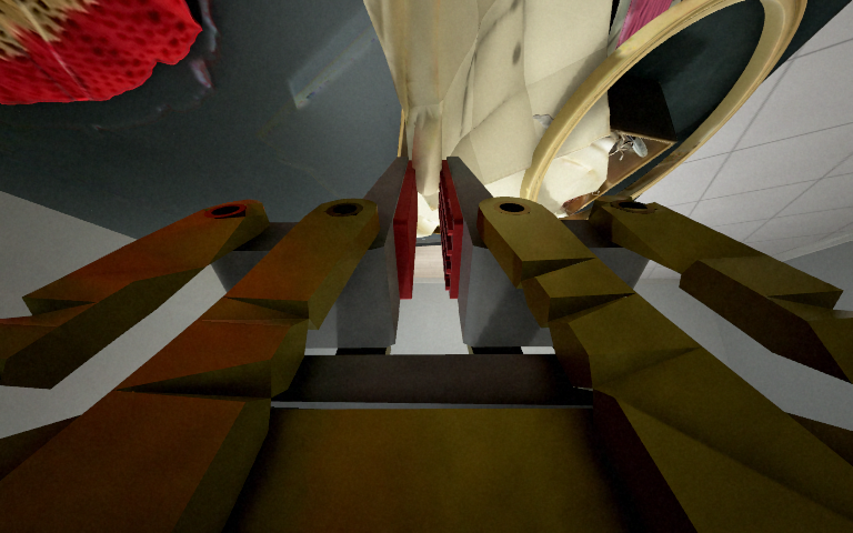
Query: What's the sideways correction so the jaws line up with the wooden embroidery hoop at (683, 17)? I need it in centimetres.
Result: 10.1 cm right, more or less.
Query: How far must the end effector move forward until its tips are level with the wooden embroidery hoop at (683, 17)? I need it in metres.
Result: About 0.039 m, forward only.
